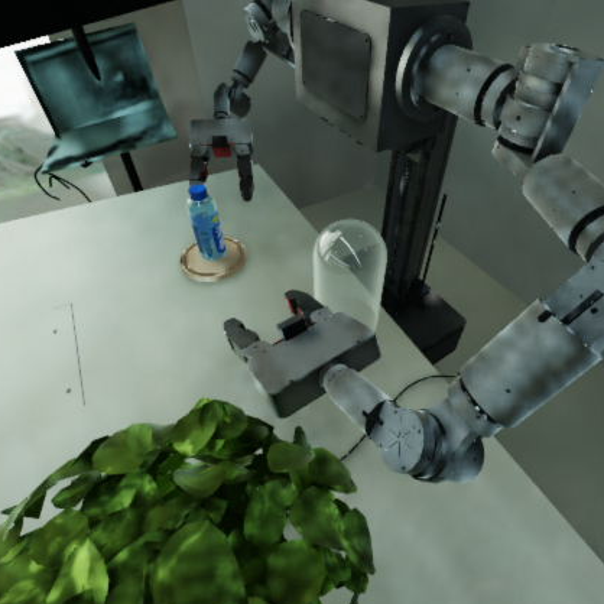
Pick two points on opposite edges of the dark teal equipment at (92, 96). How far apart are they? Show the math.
Physical span ≈ 40.7 cm
Endpoints: (42, 109), (154, 81)
Span in the image = √((154 − 42)² + (109 − 81)²) = 115 px
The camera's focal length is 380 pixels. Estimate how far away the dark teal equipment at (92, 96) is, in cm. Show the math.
Depth = focal length × physical span ÷ span in the image = 380 × 40.7 ÷ 115 = 134.5 cm
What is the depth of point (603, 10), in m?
1.275
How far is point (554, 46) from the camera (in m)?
0.490
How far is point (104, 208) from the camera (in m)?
1.190
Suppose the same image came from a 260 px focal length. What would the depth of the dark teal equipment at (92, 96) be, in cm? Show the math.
Depth = focal length × physical span ÷ span in the image = 260 × 40.7 ÷ 115 = 92.0 cm
